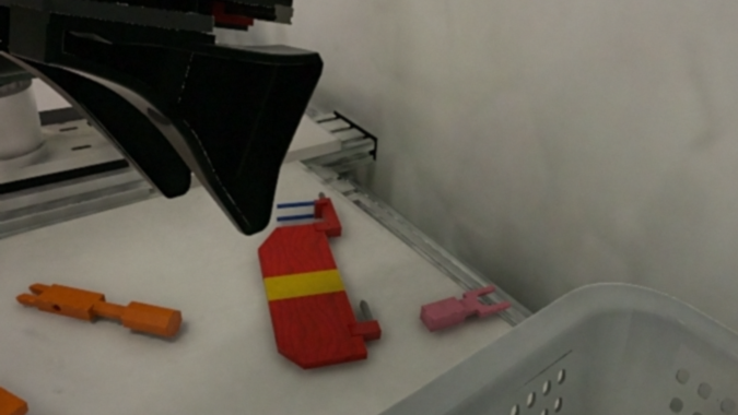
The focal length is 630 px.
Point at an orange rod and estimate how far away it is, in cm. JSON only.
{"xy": [63, 296], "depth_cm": 41.7}
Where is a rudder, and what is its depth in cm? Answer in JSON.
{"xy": [303, 287], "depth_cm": 45.5}
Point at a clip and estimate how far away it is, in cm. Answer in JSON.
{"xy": [451, 308], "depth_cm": 44.8}
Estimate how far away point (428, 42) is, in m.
0.624
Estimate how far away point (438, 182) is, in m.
0.663
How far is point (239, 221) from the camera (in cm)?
25.3
